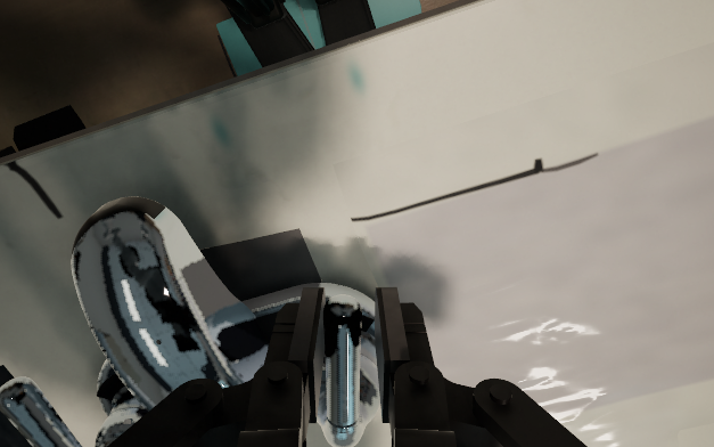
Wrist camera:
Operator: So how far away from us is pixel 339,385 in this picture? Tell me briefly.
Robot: From the viewpoint of this photo, pixel 339,385 is 16.5 centimetres away.
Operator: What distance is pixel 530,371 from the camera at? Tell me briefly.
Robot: Pixel 530,371 lies at roughly 25.3 centimetres from the camera.
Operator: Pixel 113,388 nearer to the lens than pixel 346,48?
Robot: no
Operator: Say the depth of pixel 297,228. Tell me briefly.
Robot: In camera coordinates, pixel 297,228 has a depth of 21.7 centimetres.
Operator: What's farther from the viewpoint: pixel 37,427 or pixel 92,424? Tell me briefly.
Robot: Of pixel 37,427 and pixel 92,424, the one with the larger depth is pixel 92,424.
